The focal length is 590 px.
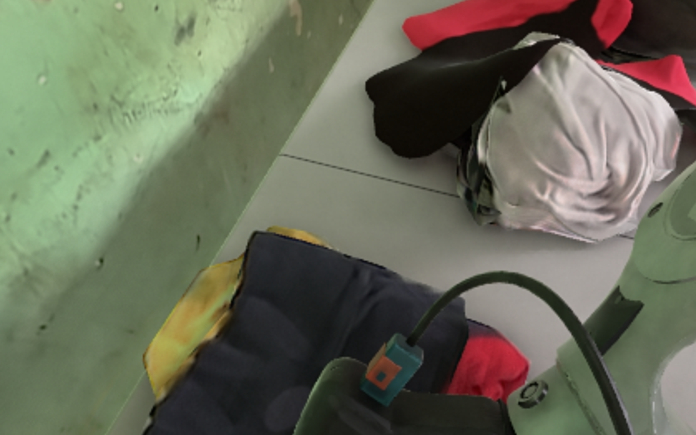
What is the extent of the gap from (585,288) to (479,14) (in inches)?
12.30

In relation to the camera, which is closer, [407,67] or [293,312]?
[293,312]

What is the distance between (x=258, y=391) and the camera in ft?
1.019

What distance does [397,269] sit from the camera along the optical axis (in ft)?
1.386

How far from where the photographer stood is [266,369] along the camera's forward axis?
0.316 metres

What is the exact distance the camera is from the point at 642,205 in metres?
0.446

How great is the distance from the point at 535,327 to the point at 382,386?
245 mm

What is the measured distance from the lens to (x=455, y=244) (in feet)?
1.421

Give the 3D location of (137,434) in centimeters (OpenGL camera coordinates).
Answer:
(-13.0, -13.4, -35.8)

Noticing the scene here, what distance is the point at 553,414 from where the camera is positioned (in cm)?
15.8

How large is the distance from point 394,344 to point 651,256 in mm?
74

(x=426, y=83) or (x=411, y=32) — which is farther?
(x=411, y=32)

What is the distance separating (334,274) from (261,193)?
0.497ft

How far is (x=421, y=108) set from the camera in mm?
471

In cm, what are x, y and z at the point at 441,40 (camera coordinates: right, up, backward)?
(8.8, 16.6, -56.7)

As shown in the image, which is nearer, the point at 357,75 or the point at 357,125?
the point at 357,125

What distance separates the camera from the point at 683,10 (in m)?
0.508

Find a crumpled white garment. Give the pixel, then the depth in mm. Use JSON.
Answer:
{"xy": [548, 176], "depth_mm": 394}
